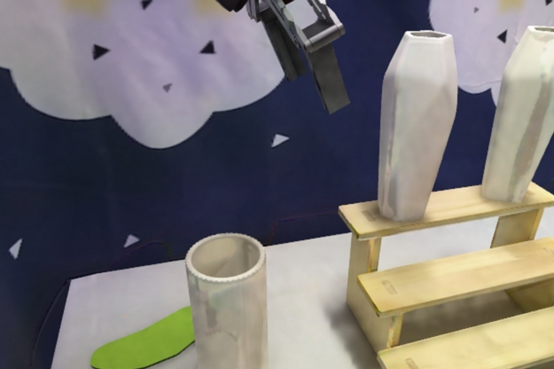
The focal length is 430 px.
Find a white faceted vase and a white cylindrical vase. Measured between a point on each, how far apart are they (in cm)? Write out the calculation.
White faceted vase: at (421, 131), depth ≈ 46.9 cm
White cylindrical vase: at (236, 342), depth ≈ 42.2 cm
Gap in the image plane ≈ 28.6 cm
Depth gap = 46.9 − 42.2 = 4.7 cm
Distance = √(gap in the image plane² + depth gap²) = √(28.6² + 4.7²) = 29.0 cm
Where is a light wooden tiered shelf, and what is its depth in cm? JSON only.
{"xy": [537, 269], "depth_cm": 55.6}
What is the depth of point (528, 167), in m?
0.551
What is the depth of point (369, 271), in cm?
55.5
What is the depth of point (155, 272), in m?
0.696
